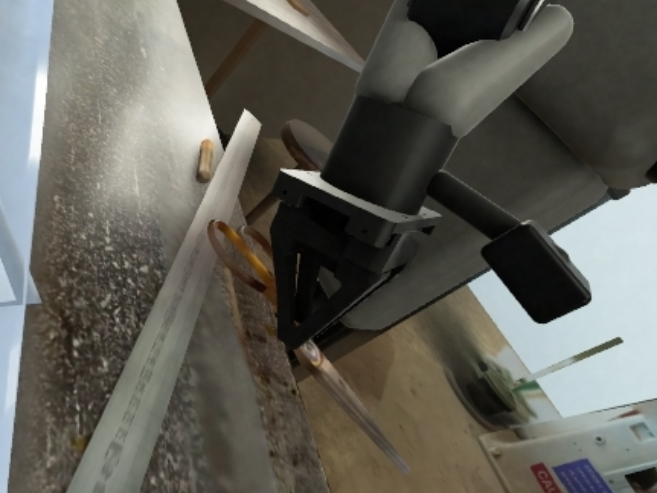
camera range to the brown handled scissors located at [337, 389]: 12 in
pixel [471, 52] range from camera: 10 in
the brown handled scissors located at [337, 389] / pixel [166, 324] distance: 4 in
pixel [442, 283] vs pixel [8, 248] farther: Pixel [442, 283]
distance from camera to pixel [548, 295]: 9 in
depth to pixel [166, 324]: 10 in
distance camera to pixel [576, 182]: 20 in
